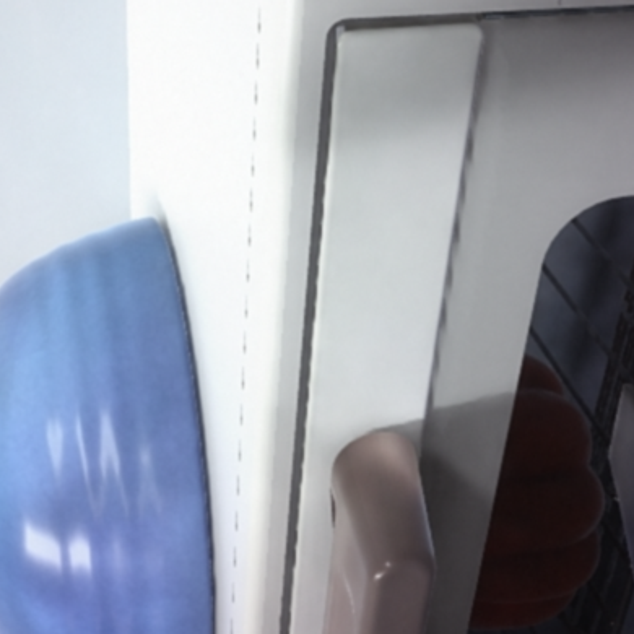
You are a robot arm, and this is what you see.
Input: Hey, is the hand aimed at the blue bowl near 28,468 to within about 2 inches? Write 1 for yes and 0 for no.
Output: 0
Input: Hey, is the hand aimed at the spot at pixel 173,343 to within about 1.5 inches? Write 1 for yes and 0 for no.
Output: 0
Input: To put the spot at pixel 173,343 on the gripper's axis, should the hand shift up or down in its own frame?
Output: Down
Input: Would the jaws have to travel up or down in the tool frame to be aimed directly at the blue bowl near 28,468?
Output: Down
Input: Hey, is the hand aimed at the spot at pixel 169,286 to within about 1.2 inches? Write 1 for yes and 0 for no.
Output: 0
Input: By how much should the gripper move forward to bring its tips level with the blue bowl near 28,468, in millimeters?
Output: Approximately 106 millimeters
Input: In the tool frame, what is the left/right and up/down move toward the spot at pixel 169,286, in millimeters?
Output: 22 millimeters left, 53 millimeters down
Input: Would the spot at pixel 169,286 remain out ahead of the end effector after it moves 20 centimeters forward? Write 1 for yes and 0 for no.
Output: 0
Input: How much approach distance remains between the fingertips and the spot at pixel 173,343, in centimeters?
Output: Approximately 12.1 centimeters
